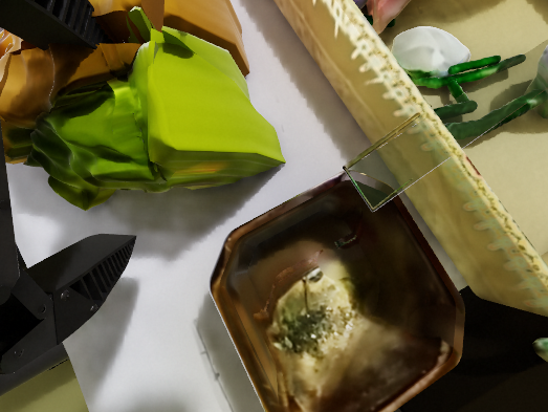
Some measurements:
What's the distance from my viewpoint to the spot at column 334, row 276, in centimeters? Number only. 20.5
Looking at this photo, would you say the spot at column 418, row 300 is nearer to the camera than the spot at column 222, row 186? Return a boolean. true
What's the straight distance from the brown pot at column 346, row 355 over to the spot at column 311, row 151, in centimeters? Number only. 15.5
